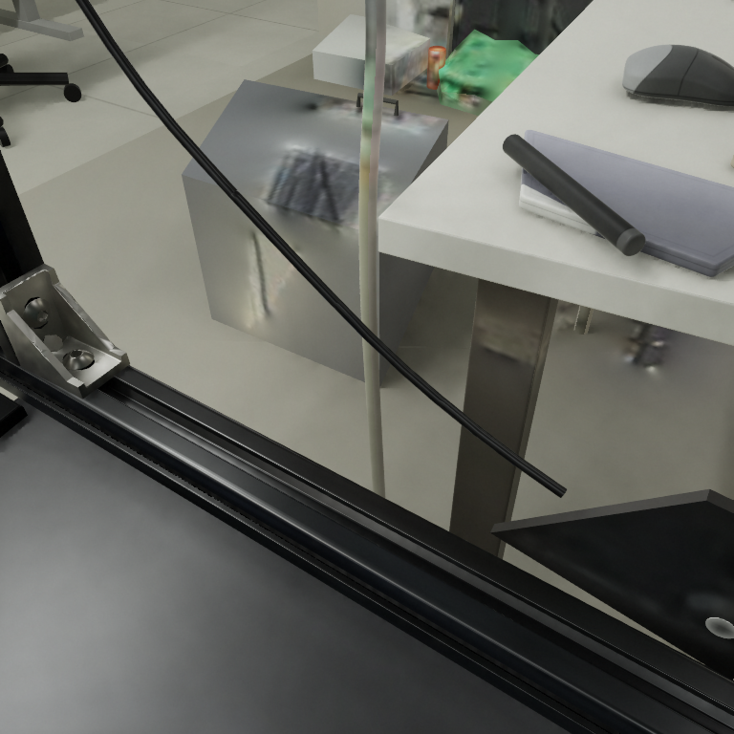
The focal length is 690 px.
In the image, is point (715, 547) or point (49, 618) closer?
point (715, 547)

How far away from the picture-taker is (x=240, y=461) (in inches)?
7.56

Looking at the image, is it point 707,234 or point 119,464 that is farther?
point 707,234

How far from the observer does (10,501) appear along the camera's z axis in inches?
7.90

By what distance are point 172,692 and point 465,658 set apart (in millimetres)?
68

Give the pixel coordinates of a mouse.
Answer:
(669, 73)

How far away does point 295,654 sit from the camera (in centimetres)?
16.6

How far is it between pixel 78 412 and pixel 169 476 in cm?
3.6

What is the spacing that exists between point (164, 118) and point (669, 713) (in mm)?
167

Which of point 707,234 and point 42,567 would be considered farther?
point 707,234

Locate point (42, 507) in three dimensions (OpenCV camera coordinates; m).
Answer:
(-0.094, 0.041, 0.199)

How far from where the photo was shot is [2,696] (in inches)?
6.28

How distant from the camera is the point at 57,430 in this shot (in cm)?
22.1

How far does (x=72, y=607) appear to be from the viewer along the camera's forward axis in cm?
17.6

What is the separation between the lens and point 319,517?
17.0 cm

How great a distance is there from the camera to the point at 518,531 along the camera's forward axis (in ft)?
0.548

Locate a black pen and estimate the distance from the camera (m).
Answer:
[547, 171], 0.482 m

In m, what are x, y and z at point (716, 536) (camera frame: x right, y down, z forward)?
(0.067, 0.033, 0.133)
